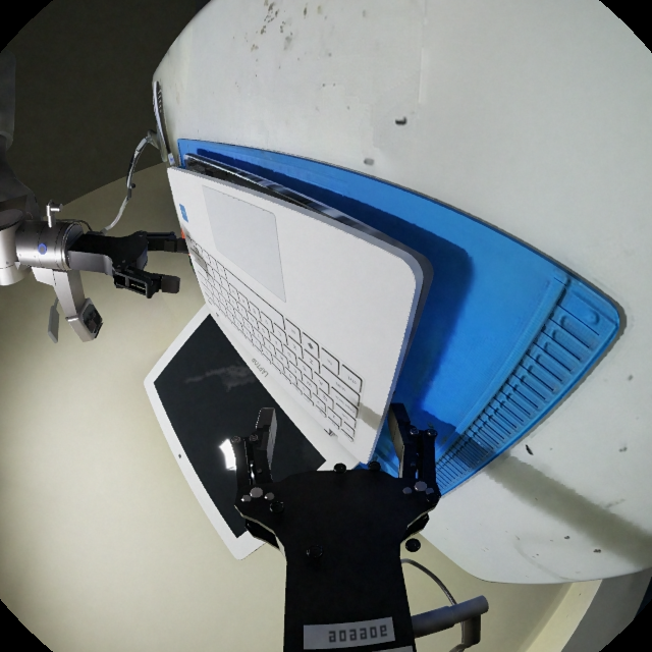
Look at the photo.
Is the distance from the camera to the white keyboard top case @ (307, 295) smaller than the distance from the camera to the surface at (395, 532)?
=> no
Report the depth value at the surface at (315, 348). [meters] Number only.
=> 0.186
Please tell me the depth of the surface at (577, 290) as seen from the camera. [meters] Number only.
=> 0.067
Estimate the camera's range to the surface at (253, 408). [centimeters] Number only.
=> 30.3
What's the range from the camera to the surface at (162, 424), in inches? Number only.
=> 13.6
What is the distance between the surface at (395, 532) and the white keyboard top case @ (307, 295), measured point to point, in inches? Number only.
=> 4.9
